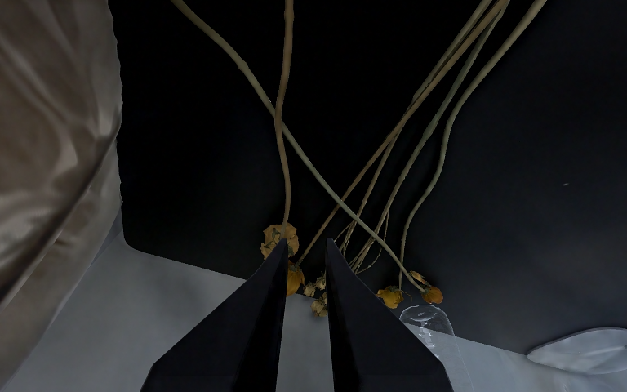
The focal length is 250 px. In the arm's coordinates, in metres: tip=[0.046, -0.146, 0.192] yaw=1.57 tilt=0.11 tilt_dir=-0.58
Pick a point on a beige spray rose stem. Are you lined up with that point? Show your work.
Beige spray rose stem: at (460, 39)
Going straight down, the gripper lands at: (316, 154)
Offset right in the image ≈ 0.080 m
Offset up in the image ≈ 0.079 m
Image right, in the arm's axes = (cos(yaw), sin(yaw)) = (cos(1.57), sin(1.57)) = (0.001, 1.000)
Image up, in the arm's axes = (-sin(yaw), cos(yaw)) = (-1.000, 0.001)
Move = offset right · image right + offset up · image up = 0.080 · (0.001, 1.000) + 0.079 · (-1.000, 0.001) = (-0.079, 0.080) m
Goal = tip + move = (0.046, -0.146) + (-0.079, 0.080) = (-0.033, -0.066) m
Length of the move = √((-0.079)² + 0.080²) = 0.112 m
Lined up (within 0.02 m)? 0.112 ≥ 0.02, so no
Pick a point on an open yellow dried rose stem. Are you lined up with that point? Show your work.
Open yellow dried rose stem: at (524, 23)
Going straight down, the gripper lands at: (316, 154)
Offset right in the image ≈ 0.112 m
Offset up in the image ≈ 0.087 m
Image right, in the arm's axes = (cos(yaw), sin(yaw)) = (cos(1.57), sin(1.57)) = (0.001, 1.000)
Image up, in the arm's axes = (-sin(yaw), cos(yaw)) = (-1.000, 0.001)
Move = offset right · image right + offset up · image up = 0.112 · (0.001, 1.000) + 0.087 · (-1.000, 0.001) = (-0.087, 0.112) m
Goal = tip + move = (0.046, -0.146) + (-0.087, 0.112) = (-0.041, -0.034) m
Length of the move = √((-0.087)² + 0.112²) = 0.142 m
Lined up (within 0.02 m)? 0.142 ≥ 0.02, so no
